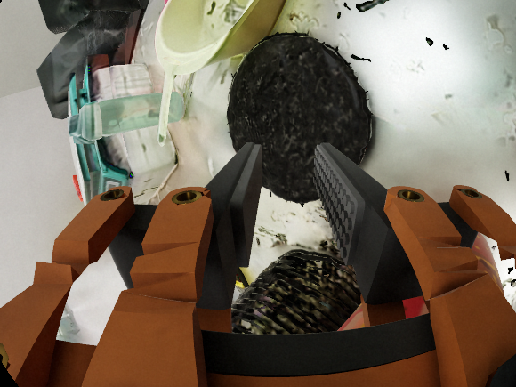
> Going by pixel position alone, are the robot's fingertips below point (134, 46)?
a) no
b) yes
b) yes
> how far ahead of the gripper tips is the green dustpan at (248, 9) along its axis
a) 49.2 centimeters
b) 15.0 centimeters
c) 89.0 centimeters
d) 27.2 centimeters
b) 15.0 centimeters
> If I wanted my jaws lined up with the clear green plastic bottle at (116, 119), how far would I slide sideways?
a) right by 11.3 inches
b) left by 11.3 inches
b) left by 11.3 inches
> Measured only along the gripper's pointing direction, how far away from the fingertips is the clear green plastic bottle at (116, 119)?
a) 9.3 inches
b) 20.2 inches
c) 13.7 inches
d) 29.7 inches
a) 9.3 inches
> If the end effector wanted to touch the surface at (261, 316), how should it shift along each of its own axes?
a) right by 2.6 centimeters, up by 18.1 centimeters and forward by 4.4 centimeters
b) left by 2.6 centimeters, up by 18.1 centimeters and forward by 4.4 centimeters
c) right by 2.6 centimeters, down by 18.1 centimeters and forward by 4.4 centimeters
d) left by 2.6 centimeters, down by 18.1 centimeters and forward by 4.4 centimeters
d) left by 2.6 centimeters, down by 18.1 centimeters and forward by 4.4 centimeters
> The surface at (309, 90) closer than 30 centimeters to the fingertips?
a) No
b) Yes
b) Yes
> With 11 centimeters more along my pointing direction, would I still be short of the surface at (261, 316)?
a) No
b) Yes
a) No
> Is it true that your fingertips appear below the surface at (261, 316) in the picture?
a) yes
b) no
b) no
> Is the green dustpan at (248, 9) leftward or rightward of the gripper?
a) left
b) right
a) left
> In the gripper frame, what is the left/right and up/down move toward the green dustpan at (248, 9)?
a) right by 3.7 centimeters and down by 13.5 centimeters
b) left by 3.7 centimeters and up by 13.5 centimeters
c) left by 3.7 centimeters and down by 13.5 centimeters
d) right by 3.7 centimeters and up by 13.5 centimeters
b) left by 3.7 centimeters and up by 13.5 centimeters
